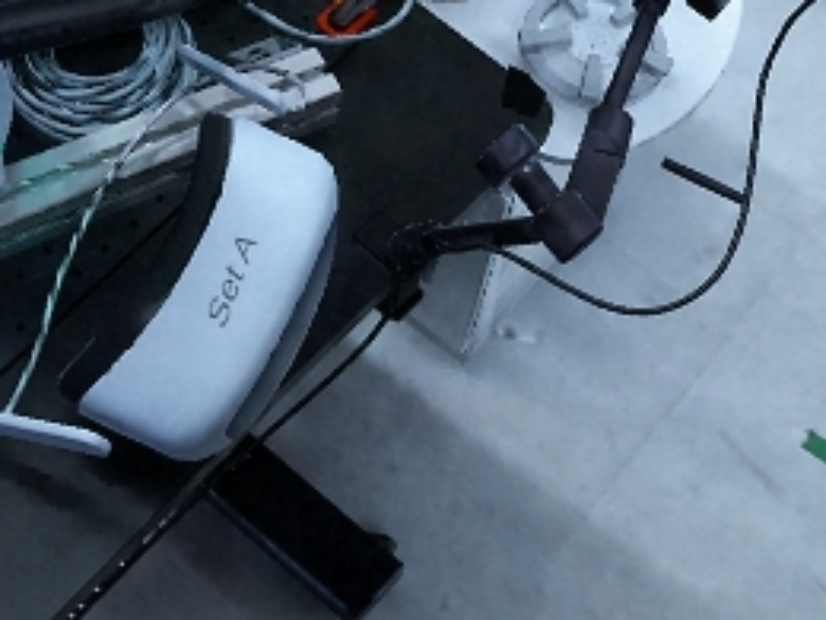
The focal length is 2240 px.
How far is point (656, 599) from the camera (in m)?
2.144
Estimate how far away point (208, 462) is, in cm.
135.9
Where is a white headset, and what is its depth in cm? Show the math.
Location: (243, 214)
Edges: (136, 441), (300, 143)
Apparent span = sqrt((300 - 136)^2 + (441 - 143)^2) = 340 px
True span ≈ 19.6 cm
Distance = focal length * true span / apparent span = 2240 * 19.6 / 340 = 129.1 cm
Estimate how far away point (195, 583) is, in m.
2.077
